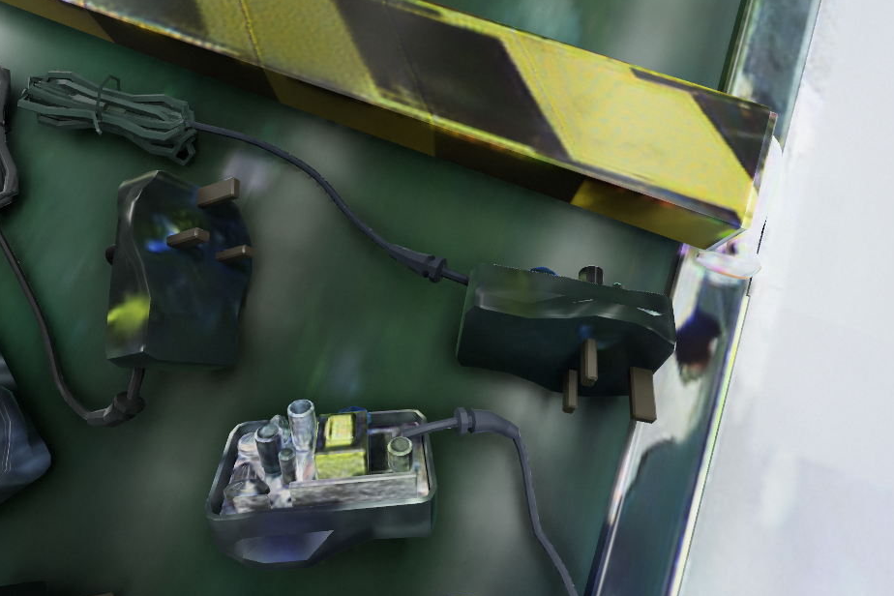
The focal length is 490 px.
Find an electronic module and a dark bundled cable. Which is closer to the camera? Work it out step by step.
Electronic module: pixel (347, 497), depth ≈ 15.7 cm
Dark bundled cable: pixel (156, 130), depth ≈ 22.3 cm
Depths: 15.7 < 22.3
Closer to the camera: electronic module
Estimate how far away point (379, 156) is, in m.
0.23
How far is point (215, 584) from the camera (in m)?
0.19
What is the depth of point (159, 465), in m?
0.20
